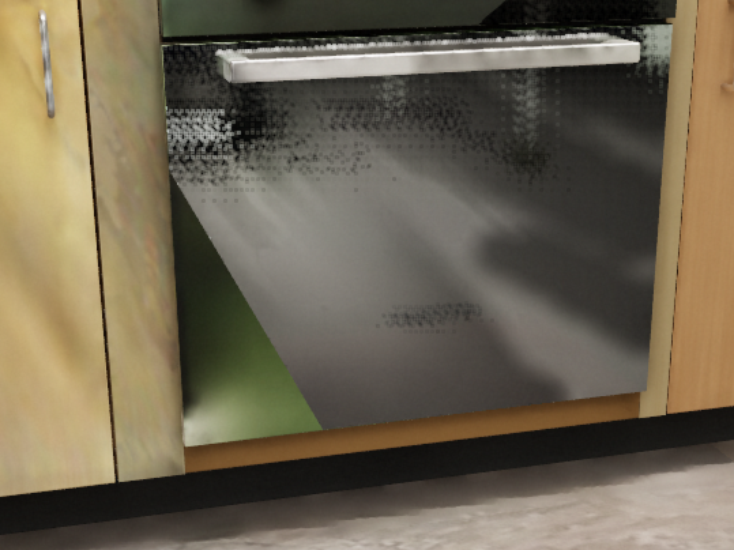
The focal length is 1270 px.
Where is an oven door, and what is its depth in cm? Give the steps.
Position in the image: (305, 313)
Opposite edges: (171, 244), (658, 224)
Apparent size = √((658 − 171)² + (244 − 224)²) = 487 px
Actual size ≈ 59.9 cm
Depth = focal length × actual size / apparent size = 1270 × 59.9 / 487 = 156.2 cm
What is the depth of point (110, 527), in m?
1.60
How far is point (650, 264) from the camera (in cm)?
159.2
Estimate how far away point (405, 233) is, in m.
1.49
